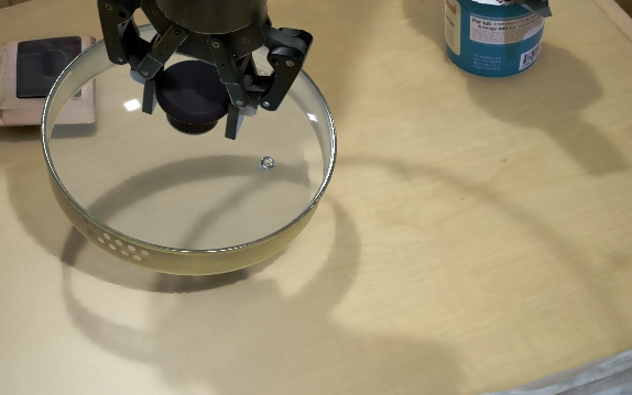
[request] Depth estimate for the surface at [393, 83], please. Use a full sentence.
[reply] The surface at [393, 83] is at a depth of 1.51 m.
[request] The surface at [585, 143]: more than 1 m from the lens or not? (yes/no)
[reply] Yes.
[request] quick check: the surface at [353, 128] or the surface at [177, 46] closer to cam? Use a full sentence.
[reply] Looking at the surface at [353, 128] and the surface at [177, 46], the camera sits closer to the surface at [177, 46].
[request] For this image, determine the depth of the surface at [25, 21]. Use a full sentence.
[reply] The z-distance from the camera to the surface at [25, 21] is 1.57 m.
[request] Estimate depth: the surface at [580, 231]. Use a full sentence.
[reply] The surface at [580, 231] has a depth from the camera of 1.39 m.
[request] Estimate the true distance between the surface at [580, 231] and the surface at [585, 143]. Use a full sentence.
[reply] A string stretched from the surface at [580, 231] to the surface at [585, 143] would measure 0.10 m.
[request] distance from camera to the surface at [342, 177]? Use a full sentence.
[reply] The depth of the surface at [342, 177] is 1.43 m.
